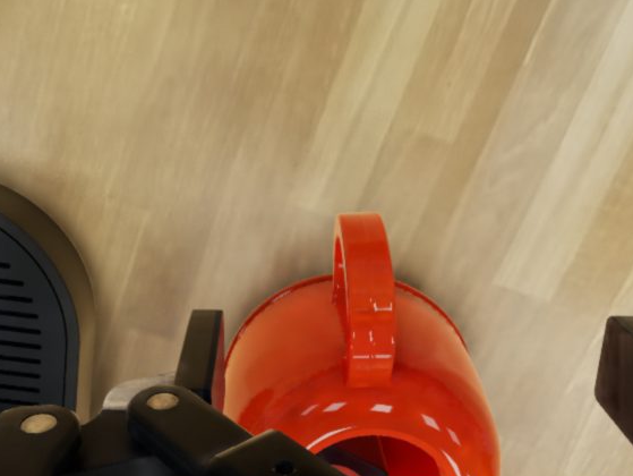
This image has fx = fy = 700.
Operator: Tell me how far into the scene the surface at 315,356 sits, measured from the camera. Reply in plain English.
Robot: Roughly 23.8 cm.
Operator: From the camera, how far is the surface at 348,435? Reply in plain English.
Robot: 22.5 cm from the camera.
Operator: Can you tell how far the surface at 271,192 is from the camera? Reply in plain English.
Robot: The surface at 271,192 sits about 28.7 cm away.
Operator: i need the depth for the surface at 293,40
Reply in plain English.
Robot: Somewhere near 27.0 cm.
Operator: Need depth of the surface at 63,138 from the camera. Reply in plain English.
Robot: 27.6 cm.
